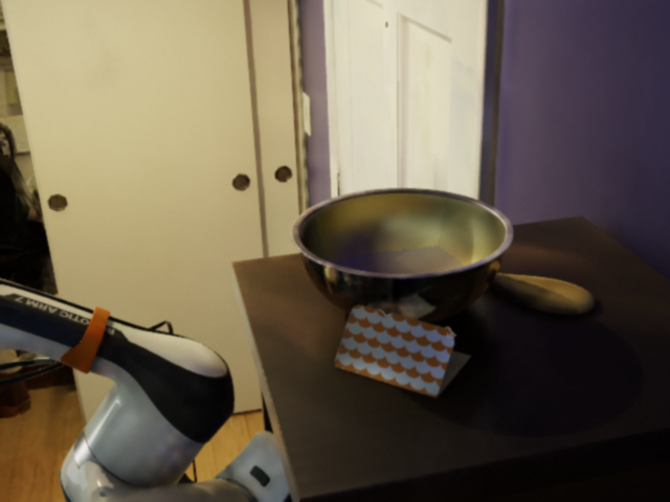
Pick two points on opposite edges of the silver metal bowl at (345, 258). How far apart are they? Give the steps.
True size ≈ 17.9 cm
Opposite edges: (292, 239), (500, 264)
Apparent size = √((500 - 292)² + (264 - 239)²) = 209 px
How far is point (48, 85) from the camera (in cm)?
245.2
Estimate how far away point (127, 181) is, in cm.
262.5
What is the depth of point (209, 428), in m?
0.686
